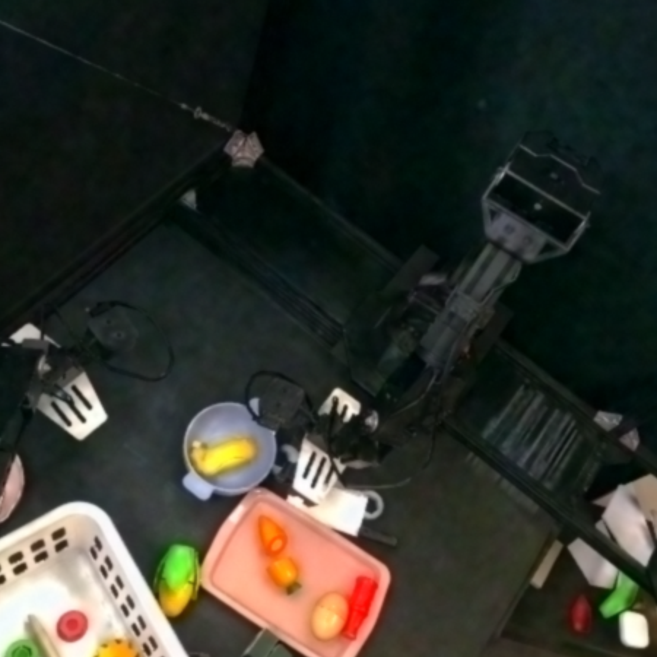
<question>Which is at a greater distance from the camera, the toy cleaver at 351,513 or the spot at 552,254?
Options: the toy cleaver at 351,513 | the spot at 552,254</question>
<answer>the toy cleaver at 351,513</answer>
<question>Say whether the spot at 533,629 is located less than 700 mm from the camera that shot this.
Options: No | Yes</question>
<answer>No</answer>
<question>How far away does the spot at 10,60 sit from the point where this was shot?
Options: 707 mm | 362 mm</question>
<answer>707 mm</answer>
<question>Say the depth of the spot at 180,520.
Options: 991 mm | 565 mm</question>
<answer>991 mm</answer>
<question>How far does the camera sit from the spot at 629,409?
Options: 1223 mm | 688 mm | 2172 mm | 388 mm</question>
<answer>1223 mm</answer>
